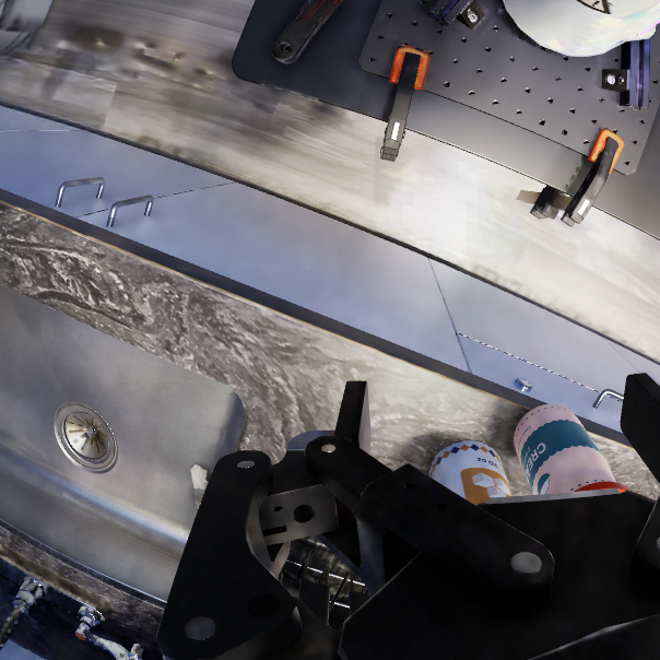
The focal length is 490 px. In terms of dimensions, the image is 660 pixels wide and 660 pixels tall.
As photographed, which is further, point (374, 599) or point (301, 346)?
point (301, 346)

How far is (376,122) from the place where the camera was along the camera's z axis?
116.5 cm

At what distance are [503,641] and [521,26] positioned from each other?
1.581 ft

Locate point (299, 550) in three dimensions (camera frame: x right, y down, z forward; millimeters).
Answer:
(-39, 239, 505)

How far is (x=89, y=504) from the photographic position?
71.7cm

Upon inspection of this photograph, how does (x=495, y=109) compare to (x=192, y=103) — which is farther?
(x=192, y=103)

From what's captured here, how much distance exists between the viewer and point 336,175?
1219mm

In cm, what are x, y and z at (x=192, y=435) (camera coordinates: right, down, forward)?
(-19.5, 14.4, 66.7)

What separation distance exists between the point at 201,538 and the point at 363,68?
1.512 feet

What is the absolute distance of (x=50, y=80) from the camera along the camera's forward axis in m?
1.217

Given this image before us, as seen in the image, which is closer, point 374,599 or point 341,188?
point 374,599

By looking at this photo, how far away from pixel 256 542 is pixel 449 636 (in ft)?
0.148

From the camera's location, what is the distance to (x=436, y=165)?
3.865 feet

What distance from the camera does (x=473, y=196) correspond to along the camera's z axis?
1.189 m

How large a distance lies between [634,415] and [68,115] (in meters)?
1.572

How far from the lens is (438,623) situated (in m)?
0.065

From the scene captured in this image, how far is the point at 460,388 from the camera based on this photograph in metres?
0.442

